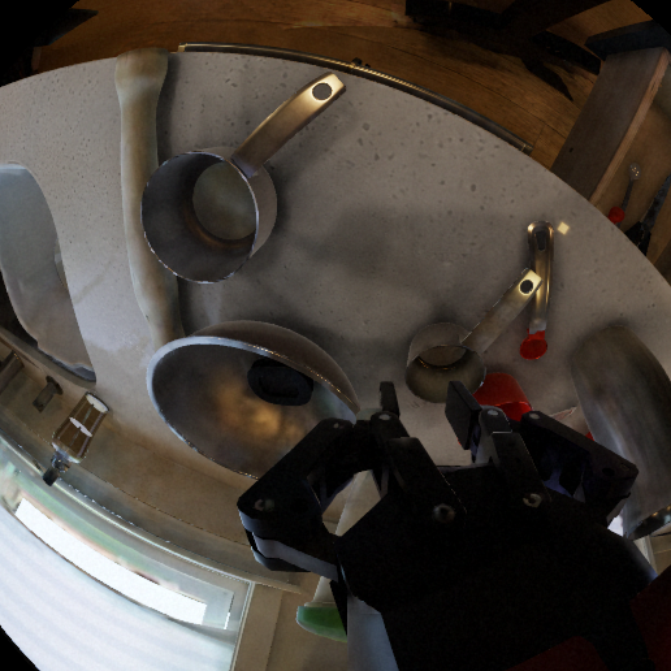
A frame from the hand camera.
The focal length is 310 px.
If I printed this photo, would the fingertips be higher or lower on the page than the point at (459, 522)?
The fingertips are higher in the photo.
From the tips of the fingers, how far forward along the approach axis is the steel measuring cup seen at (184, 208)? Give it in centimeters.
Looks like 5.9 centimeters.
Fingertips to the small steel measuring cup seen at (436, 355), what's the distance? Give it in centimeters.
Something like 9.4 centimeters.
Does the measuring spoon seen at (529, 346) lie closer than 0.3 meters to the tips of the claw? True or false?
true
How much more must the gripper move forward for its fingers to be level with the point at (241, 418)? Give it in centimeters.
About 12.3 centimeters along the axis.
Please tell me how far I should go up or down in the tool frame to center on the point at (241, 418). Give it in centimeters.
Move the gripper 8.9 centimeters down.
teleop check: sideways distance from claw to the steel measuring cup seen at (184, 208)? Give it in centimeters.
Estimate: 16.3 centimeters to the left.
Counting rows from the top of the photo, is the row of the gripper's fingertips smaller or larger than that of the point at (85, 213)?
The row number is larger for the gripper's fingertips.
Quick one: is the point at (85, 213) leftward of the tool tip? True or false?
true
